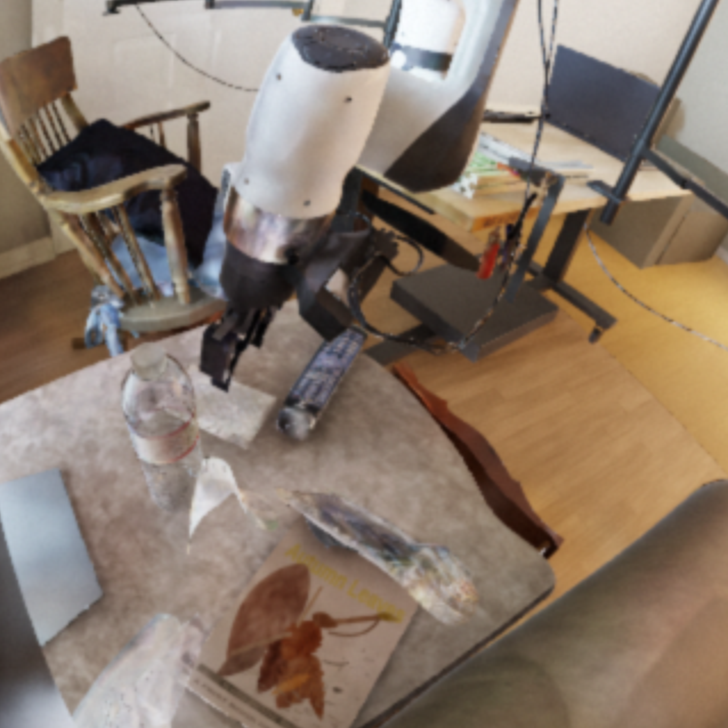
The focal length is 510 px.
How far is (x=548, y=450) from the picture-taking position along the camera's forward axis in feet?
4.537

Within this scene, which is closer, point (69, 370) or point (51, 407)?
point (51, 407)

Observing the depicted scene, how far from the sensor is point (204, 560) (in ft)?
1.520

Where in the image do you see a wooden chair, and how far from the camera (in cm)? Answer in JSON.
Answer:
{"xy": [49, 65], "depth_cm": 89.1}

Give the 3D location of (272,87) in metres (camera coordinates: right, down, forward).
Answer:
(-0.065, -0.186, 0.310)

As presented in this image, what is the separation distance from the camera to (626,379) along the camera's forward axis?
5.605 feet

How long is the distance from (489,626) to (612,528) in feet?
3.133

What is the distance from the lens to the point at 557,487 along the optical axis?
1.289m

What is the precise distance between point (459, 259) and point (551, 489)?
0.773m

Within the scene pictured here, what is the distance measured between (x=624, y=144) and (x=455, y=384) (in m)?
0.880

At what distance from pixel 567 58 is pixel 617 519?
1.338 meters

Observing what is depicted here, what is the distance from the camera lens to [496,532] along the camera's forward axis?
53.1cm

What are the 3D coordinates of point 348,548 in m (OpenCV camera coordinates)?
(-0.018, 0.174, 0.466)

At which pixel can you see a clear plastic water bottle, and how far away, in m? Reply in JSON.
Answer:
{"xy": [160, 427], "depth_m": 0.396}

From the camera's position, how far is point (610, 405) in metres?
1.585

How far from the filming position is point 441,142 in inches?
15.27

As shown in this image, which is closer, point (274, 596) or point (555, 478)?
point (274, 596)

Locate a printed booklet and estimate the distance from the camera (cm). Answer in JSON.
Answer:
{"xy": [327, 649], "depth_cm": 40.8}

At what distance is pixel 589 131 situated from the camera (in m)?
1.322

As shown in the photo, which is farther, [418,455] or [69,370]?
[69,370]
